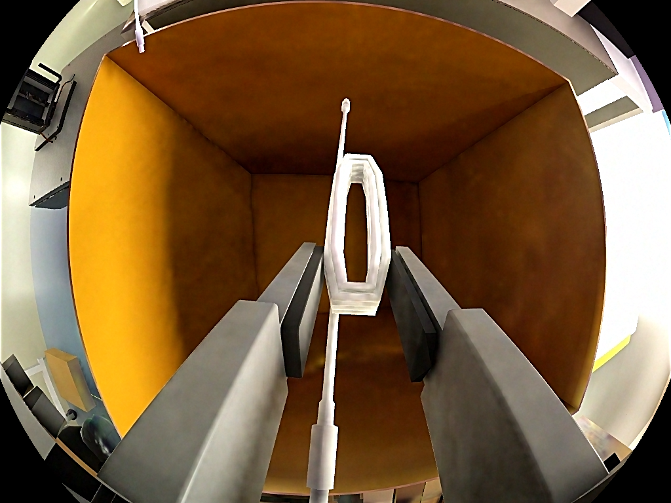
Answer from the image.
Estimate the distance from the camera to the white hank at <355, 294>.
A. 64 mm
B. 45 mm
A
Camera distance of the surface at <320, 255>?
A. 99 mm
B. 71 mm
B
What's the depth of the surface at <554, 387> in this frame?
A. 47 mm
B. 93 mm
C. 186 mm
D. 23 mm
C
